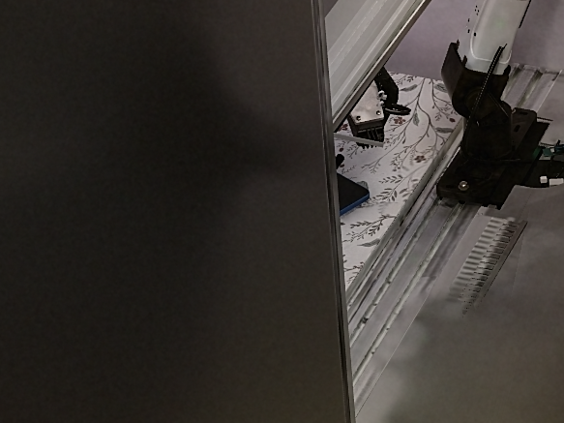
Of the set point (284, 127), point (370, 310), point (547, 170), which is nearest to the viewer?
point (284, 127)

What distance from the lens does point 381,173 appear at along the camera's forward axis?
3.027 metres

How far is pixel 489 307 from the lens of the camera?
278.3 centimetres

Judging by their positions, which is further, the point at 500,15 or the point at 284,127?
the point at 500,15

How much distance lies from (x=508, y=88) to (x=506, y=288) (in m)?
0.451

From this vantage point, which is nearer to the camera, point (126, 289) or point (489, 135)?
point (126, 289)

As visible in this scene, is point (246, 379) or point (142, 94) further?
point (246, 379)

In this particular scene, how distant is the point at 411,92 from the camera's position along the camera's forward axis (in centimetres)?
317.3

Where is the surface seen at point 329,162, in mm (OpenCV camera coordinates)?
(36, -37, 1778)

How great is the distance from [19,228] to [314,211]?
0.928 feet

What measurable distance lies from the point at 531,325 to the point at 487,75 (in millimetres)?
332

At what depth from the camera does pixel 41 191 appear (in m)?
1.893

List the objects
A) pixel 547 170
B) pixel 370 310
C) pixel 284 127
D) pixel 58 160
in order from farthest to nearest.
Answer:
1. pixel 547 170
2. pixel 370 310
3. pixel 58 160
4. pixel 284 127

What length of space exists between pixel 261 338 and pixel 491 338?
0.893 metres

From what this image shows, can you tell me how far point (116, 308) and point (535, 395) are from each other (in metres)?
0.841

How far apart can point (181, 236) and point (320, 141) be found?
17.6 cm

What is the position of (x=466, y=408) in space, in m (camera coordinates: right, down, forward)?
(0.207, 0.221, 2.643)

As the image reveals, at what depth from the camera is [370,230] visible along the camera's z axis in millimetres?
2931

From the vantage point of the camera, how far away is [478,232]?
2.900 meters

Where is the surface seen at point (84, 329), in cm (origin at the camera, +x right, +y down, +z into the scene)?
(-16.5, 9.9, 196.9)

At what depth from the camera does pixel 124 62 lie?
69.81 inches

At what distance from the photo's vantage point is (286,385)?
1905 millimetres

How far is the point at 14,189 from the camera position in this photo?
1905 mm
